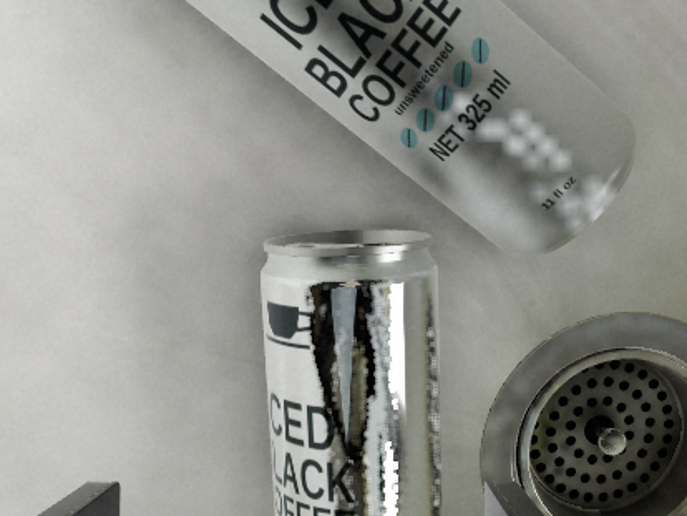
- What depth would a depth sensor at the camera report for the silver can located at (370, 463)?
A) 186 mm
B) 381 mm
C) 266 mm
D) 545 mm
- A)
- Am I right that pixel (63, 329) is closer to the camera than pixel (326, 311), or not?
A) No
B) Yes
- A)
- Report the point-to-point distance between pixel (326, 311) and the silver can located at (370, 463).
A) 98 mm
B) 48 mm
- B)
- Depth to pixel (634, 138), please.
A) 184 mm
B) 392 mm
- A)
- whether pixel (390, 380) is farther from the viewer than pixel (500, 326)
A) Yes
B) No
- B)
- Where along the depth axis is pixel (374, 281), counting from the camera?
A) 180 mm
B) 893 mm
C) 307 mm
D) 523 mm
- A)
- Distance from pixel (500, 326) to pixel (374, 281)?
A) 54 mm
B) 34 mm
C) 86 mm
- C)
